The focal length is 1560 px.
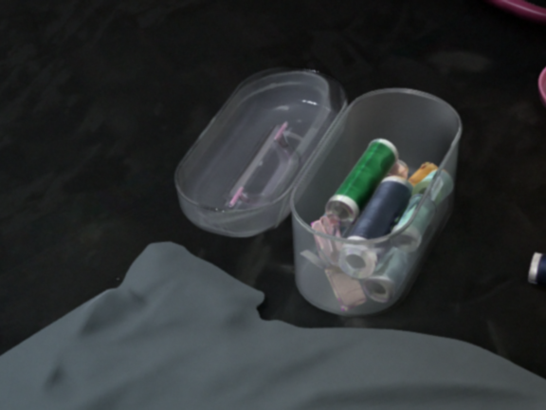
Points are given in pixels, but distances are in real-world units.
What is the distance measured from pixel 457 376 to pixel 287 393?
82mm

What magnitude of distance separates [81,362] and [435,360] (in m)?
0.17

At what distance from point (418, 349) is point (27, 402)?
7.62 inches

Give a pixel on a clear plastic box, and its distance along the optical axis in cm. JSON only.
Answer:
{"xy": [266, 149], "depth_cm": 85.5}

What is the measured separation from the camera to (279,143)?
865 mm

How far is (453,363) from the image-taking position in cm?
76.9

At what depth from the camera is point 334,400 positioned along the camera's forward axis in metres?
0.75

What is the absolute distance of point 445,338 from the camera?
792mm

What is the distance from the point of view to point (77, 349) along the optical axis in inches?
30.67

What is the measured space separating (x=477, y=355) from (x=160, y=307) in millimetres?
162

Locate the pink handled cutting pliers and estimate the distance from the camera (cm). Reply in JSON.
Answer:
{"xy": [543, 18], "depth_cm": 99.7}

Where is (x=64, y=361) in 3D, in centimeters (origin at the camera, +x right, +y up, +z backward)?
(-10.3, -7.7, -77.2)

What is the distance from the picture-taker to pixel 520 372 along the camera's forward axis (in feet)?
2.53

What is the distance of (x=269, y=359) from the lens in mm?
769

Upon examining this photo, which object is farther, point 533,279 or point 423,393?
point 533,279

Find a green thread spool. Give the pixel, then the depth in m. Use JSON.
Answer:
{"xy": [361, 193], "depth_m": 0.839}

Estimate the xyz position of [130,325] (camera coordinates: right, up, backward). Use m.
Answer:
(-0.073, -0.061, -0.796)

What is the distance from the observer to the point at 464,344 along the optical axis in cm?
78.8
